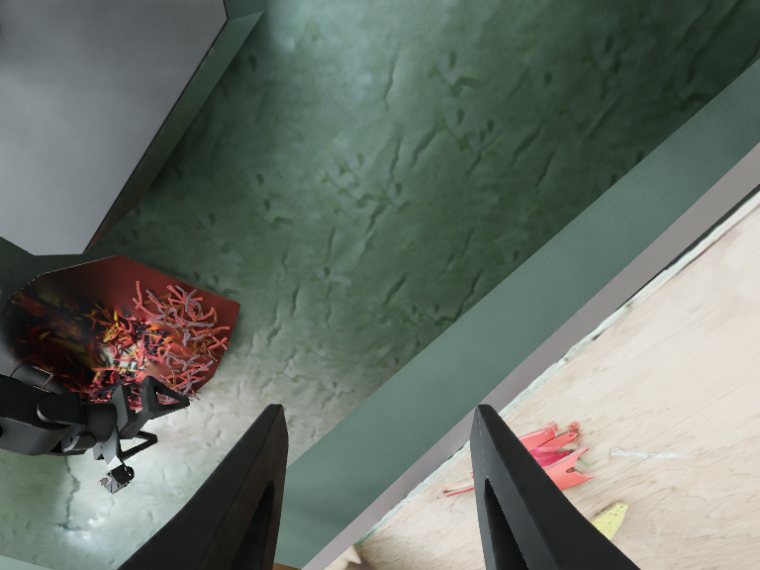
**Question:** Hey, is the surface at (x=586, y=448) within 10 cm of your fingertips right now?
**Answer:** No.

